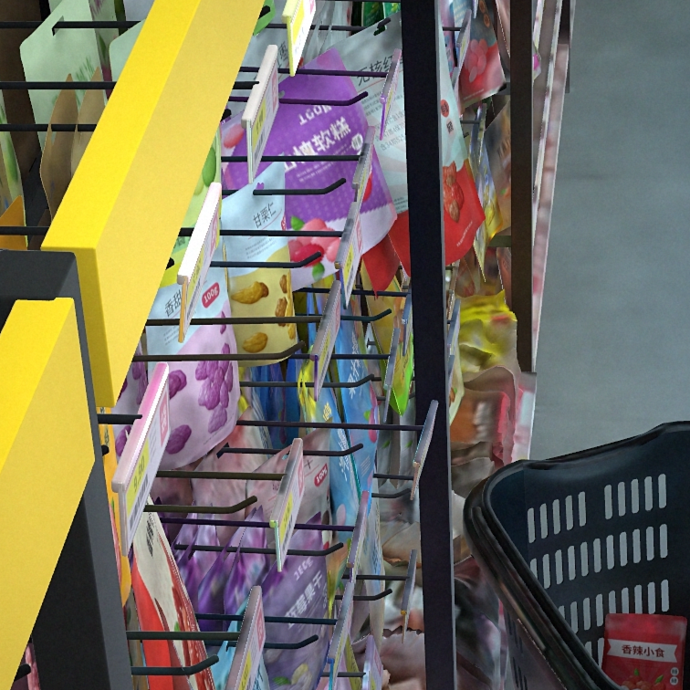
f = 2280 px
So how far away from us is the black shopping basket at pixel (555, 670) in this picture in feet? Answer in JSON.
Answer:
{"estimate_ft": 8.5}
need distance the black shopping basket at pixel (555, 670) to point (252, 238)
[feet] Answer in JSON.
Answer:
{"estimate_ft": 2.6}
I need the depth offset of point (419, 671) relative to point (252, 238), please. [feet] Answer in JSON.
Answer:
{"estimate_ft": 2.9}
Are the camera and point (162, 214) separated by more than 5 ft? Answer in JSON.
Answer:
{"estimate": false}
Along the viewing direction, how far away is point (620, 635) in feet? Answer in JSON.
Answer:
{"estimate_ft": 9.9}
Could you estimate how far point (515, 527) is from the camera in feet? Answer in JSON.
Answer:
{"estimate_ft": 9.5}
